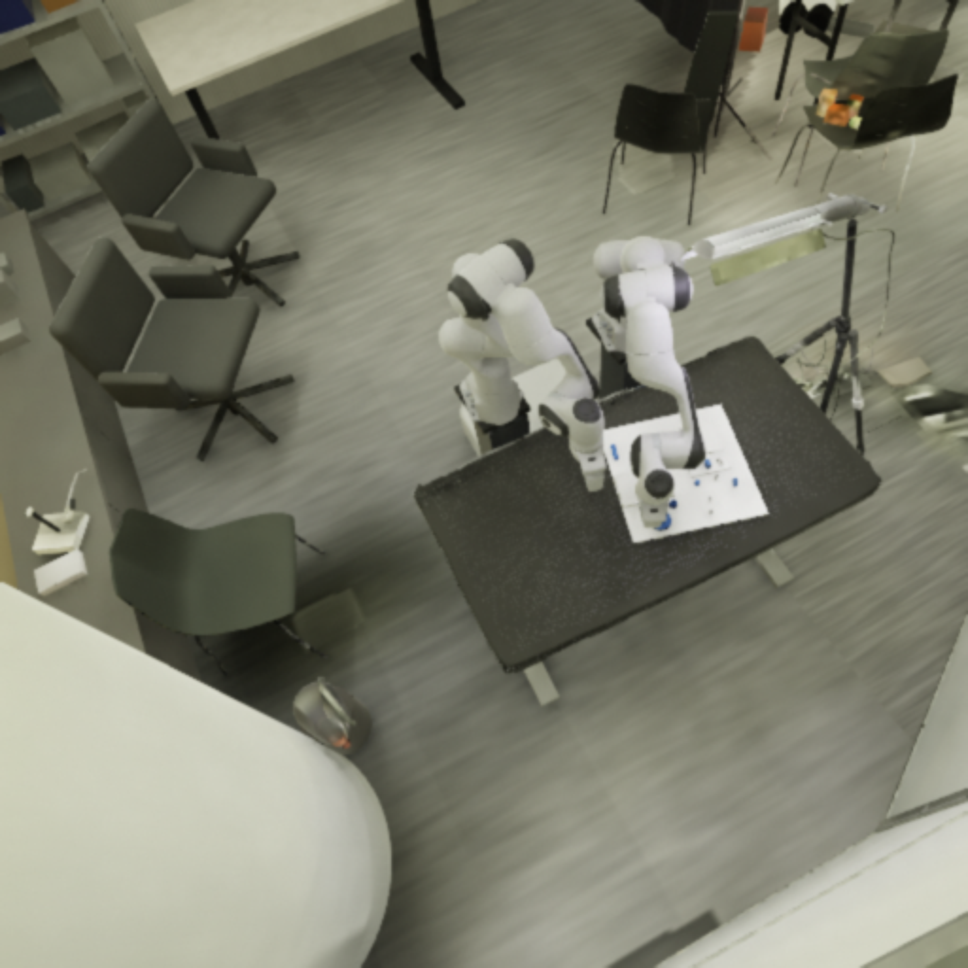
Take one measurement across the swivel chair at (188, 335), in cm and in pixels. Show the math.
True span ≈ 64.8 cm
Edges: (138, 408), (225, 283)
Apparent span = √((225 − 138)² + (408 − 283)²) = 152 px
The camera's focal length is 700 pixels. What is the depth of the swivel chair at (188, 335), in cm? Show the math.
Distance = focal length × true span ÷ apparent span = 700 × 64.8 ÷ 152 = 298.4 cm
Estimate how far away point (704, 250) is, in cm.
135.2
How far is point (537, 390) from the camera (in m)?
2.893
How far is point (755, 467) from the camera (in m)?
2.026
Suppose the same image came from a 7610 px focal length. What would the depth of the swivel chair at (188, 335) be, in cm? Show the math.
Distance = focal length × true span ÷ apparent span = 7610 × 64.8 ÷ 152 = 3244.3 cm
